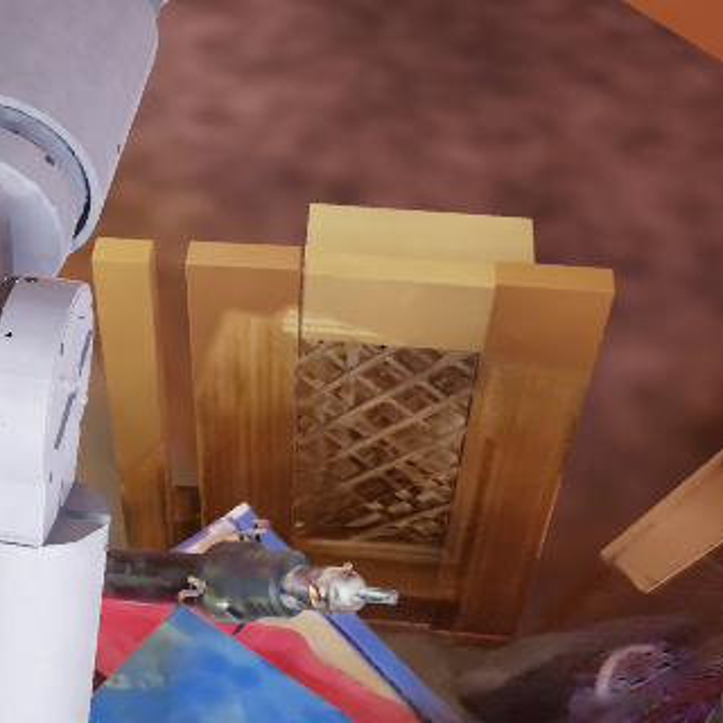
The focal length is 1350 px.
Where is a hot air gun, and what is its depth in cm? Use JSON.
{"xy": [263, 575], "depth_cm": 70.5}
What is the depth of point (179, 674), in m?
0.683
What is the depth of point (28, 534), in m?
0.385
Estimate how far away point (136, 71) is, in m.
0.497
